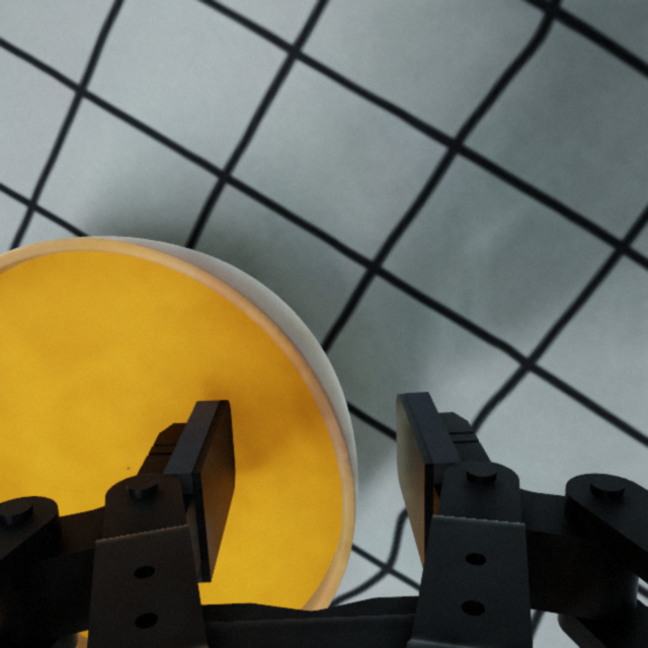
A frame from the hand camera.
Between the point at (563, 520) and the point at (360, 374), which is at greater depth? The point at (360, 374).
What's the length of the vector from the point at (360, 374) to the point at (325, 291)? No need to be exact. About 3 centimeters.
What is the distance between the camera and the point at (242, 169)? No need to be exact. About 19 centimeters.
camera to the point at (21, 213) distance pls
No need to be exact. About 21 centimeters.
